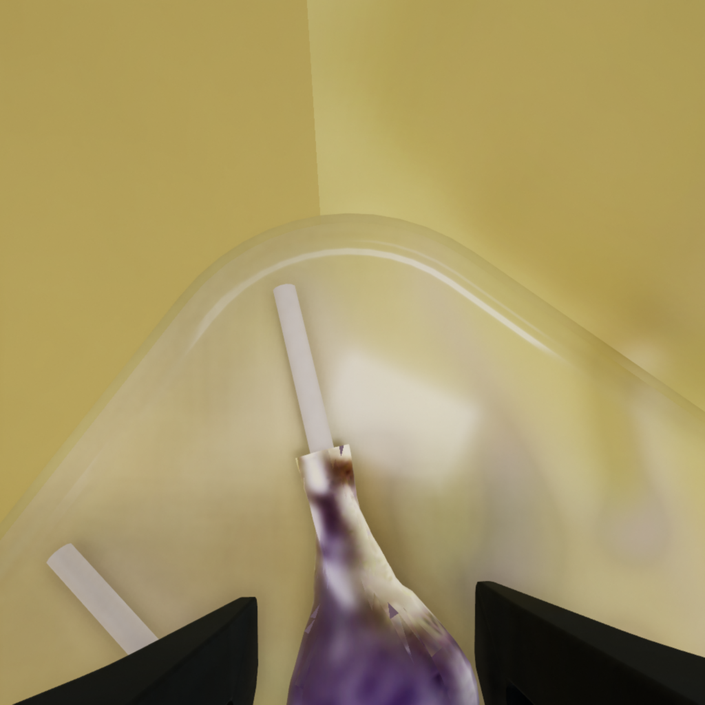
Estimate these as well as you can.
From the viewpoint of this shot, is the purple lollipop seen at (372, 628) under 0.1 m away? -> Yes
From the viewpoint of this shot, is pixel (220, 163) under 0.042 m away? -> No
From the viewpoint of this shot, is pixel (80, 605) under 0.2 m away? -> Yes
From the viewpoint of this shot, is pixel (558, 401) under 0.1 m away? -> Yes
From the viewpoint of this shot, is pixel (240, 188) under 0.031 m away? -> No
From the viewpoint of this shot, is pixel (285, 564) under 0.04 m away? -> No
